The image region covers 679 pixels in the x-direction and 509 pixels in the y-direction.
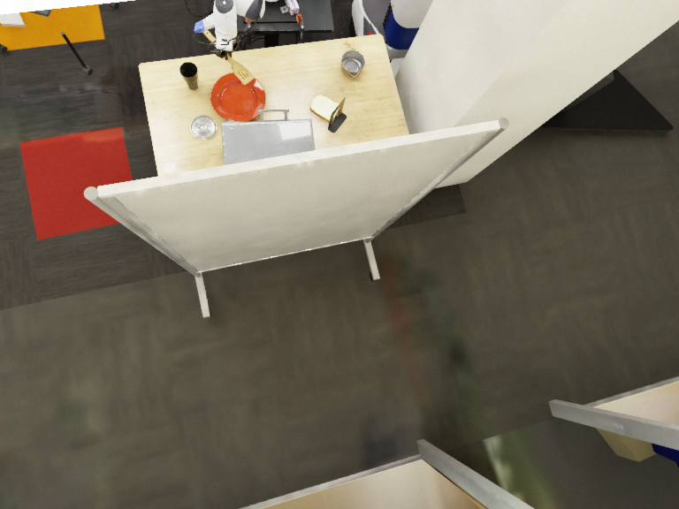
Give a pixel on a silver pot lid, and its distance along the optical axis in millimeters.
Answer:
(201, 126), 2238 millimeters

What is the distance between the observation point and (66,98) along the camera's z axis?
9.725 feet

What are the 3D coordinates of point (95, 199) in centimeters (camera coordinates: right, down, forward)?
(-56.4, -12.7, 110.6)

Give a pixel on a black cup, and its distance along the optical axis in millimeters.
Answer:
[189,70], 2201 millimeters

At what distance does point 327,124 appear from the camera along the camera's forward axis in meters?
2.332

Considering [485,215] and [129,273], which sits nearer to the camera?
[129,273]

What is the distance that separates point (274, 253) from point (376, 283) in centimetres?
79.1

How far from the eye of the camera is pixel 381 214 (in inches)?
84.06

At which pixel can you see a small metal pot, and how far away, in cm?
[347, 65], 240.5 cm

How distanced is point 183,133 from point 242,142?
0.403 meters

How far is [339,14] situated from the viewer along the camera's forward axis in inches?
131.56

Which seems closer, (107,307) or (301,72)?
(301,72)

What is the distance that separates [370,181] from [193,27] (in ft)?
7.638

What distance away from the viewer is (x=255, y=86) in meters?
2.299

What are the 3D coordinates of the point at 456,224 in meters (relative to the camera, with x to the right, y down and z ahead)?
(0.783, -0.198, 3.204)

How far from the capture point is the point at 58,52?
3.005 m

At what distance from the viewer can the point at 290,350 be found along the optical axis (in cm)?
290.6

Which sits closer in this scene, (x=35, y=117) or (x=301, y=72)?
(x=301, y=72)

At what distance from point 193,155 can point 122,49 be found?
140.5cm

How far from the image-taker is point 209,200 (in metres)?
1.328
